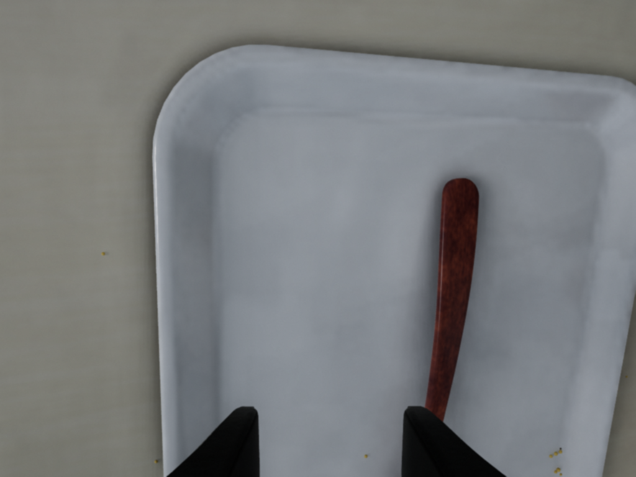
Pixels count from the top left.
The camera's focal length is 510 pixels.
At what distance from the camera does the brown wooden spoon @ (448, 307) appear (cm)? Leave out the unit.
18.6
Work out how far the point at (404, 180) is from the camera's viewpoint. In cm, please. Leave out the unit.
18.2
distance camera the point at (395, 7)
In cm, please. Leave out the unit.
17.2
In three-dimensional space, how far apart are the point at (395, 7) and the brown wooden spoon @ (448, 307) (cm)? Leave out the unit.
10.7
